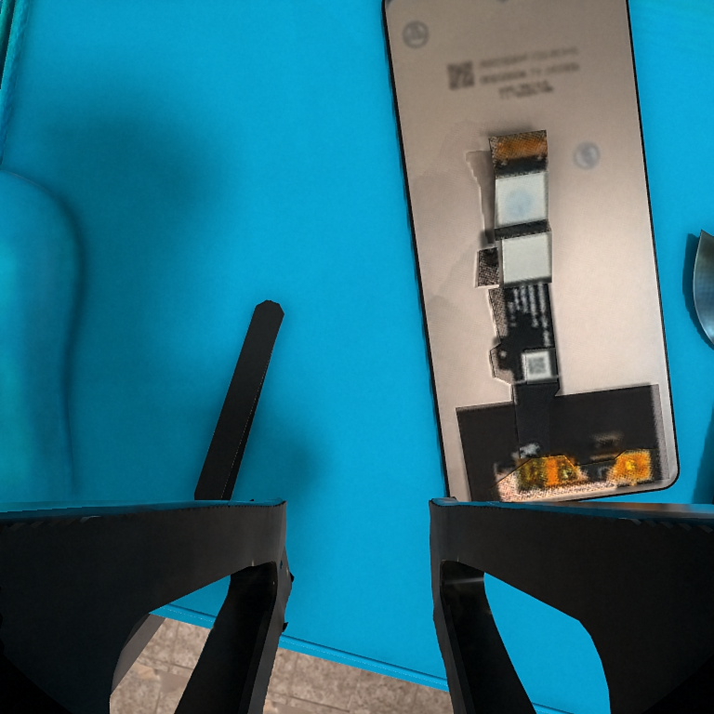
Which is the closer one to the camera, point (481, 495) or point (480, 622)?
point (480, 622)

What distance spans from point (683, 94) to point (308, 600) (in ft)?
0.649

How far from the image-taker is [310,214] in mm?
149

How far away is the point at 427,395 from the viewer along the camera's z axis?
150 mm

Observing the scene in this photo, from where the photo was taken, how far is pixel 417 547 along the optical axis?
0.501 feet

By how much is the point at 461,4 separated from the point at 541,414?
0.417 ft

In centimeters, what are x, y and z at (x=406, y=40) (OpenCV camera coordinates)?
(1.5, -9.6, 14.3)

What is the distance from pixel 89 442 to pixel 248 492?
54 mm

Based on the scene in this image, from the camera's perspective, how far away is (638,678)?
26 mm

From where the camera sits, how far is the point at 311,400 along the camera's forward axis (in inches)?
5.96

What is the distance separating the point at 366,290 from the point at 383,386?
0.031 metres

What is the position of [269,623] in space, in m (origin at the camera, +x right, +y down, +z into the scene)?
(-0.013, 0.039, 0.069)

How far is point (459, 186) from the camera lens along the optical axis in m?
0.145

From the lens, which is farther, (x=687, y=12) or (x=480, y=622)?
(x=687, y=12)

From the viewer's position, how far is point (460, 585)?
2.90 inches

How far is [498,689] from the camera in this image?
61 mm
